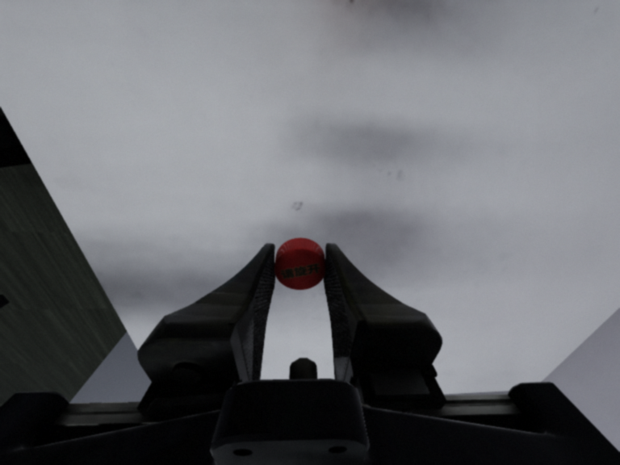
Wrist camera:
[request] Guess how far the red bottle cap at (295, 272) is from the lens.
[reply] 11.4 centimetres
[request] Guess how far pixel (189, 172) is from the lens.
[reply] 15.0 centimetres
[request] Guess how far pixel (205, 288) is from the lens.
[reply] 20.2 centimetres
[request] Guess how far pixel (435, 94) is from the lens.
[reply] 13.7 centimetres
[request] Guess how far pixel (277, 186) is from the lens.
[reply] 16.0 centimetres
[request] Guess how far pixel (571, 190) is from the lens.
[reply] 17.7 centimetres
